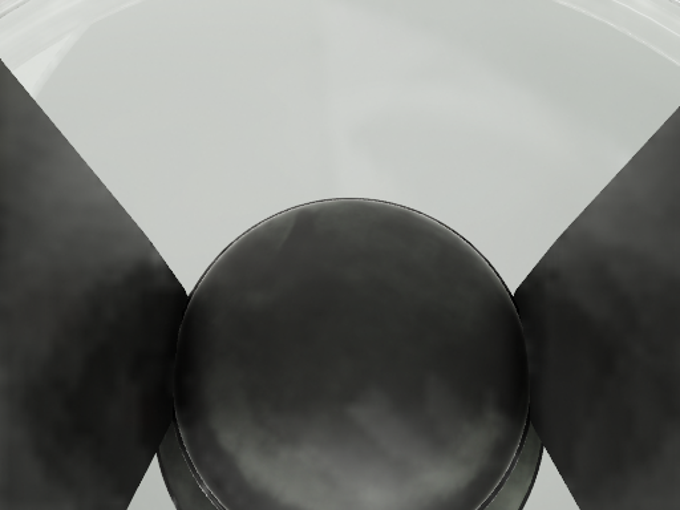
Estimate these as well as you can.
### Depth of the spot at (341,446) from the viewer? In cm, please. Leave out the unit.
7.1

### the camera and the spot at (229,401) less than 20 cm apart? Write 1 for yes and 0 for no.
1

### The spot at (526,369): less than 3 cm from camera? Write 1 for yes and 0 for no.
0

